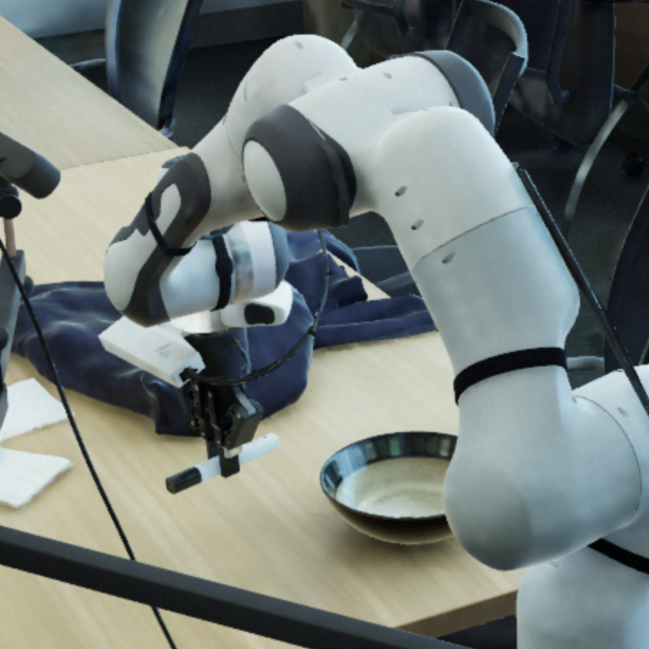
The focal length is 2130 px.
**Question:** How far from the camera would you say the chair seen at 643,289 is?
Options: 9.0ft | 4.2ft
**Answer:** 9.0ft

**Question:** Which has the lower depth value, the paper towel seen at 26,480 or the spot at pixel 388,631?
Options: the paper towel seen at 26,480 | the spot at pixel 388,631
**Answer:** the spot at pixel 388,631

**Question:** Ranking the spot at pixel 42,325 and the spot at pixel 2,95 by distance from the camera, which comes out farther?
Options: the spot at pixel 42,325 | the spot at pixel 2,95
**Answer:** the spot at pixel 2,95

**Question:** How far away from the viewer does the spot at pixel 111,496 sit?
Options: 14.2ft | 25.3ft | 45.2ft | 7.9ft
**Answer:** 7.9ft

**Question:** Find the real distance, not the image one, between the paper towel seen at 26,480 and the chair seen at 643,289.
Options: 6.9ft | 1.8ft | 2.8ft | 4.4ft
**Answer:** 2.8ft

**Question:** Camera distance of the spot at pixel 526,328?
Options: 1.2ft | 2.5ft | 0.5ft | 5.2ft
**Answer:** 5.2ft

**Question:** How far away does the spot at pixel 368,352 sit from the point where this was shot?
Options: 18.6ft | 2.1ft | 4.3ft | 9.0ft
**Answer:** 9.0ft

